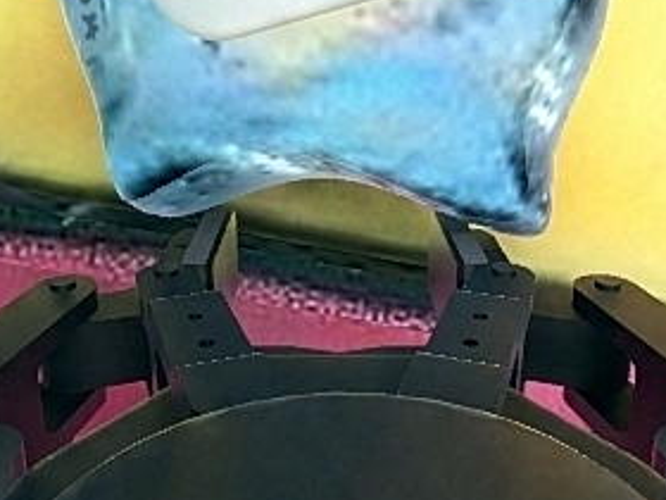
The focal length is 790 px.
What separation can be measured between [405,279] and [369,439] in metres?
0.16

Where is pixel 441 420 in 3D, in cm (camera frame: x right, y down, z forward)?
(0.9, 1.3, 6.4)

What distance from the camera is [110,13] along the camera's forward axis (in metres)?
0.16

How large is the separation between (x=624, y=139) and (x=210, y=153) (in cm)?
11.9

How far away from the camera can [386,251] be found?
221mm

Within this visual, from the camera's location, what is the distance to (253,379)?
10.2 cm

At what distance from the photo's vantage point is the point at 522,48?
150 mm

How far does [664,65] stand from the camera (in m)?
0.22

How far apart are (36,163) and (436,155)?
11.9 centimetres

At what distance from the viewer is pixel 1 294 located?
222mm

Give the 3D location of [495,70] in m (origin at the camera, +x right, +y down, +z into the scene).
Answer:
(0.032, -0.035, 0.152)

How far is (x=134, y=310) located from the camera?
0.488 feet

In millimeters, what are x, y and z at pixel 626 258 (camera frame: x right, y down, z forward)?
(82, 2, 222)

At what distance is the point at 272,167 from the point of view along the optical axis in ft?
0.59

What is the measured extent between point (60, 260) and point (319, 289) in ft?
0.24

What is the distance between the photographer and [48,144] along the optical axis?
218 millimetres
